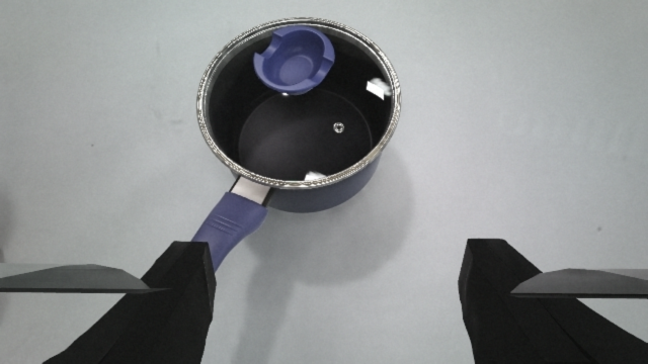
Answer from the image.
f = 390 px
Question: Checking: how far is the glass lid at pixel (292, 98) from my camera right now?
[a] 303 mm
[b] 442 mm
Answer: a

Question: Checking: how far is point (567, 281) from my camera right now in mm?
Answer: 16 mm

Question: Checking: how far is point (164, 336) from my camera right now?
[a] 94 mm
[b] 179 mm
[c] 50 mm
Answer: a

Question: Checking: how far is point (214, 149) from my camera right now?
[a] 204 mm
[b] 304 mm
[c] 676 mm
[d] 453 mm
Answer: b

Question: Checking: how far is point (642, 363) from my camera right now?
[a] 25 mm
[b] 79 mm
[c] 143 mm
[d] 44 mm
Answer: b

